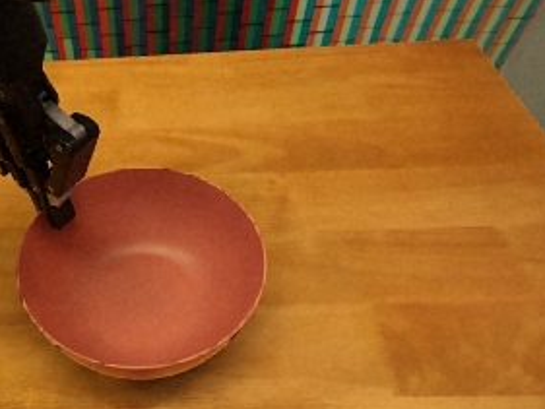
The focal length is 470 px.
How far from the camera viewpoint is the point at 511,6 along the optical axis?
0.996 metres

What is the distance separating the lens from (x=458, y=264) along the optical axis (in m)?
0.462

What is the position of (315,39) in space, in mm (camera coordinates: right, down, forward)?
(44, -278, 937)

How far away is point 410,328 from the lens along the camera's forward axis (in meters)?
0.408

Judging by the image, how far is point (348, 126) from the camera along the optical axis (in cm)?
57.0

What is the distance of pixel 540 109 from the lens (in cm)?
150.9

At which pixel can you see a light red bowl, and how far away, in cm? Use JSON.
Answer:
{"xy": [144, 313], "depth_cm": 34.3}

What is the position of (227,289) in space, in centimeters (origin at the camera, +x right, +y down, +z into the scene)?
(-3.9, 6.6, 35.8)

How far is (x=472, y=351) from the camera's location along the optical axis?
0.404 metres

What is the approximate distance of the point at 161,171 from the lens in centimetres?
36.5

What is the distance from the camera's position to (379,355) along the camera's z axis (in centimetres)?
38.5
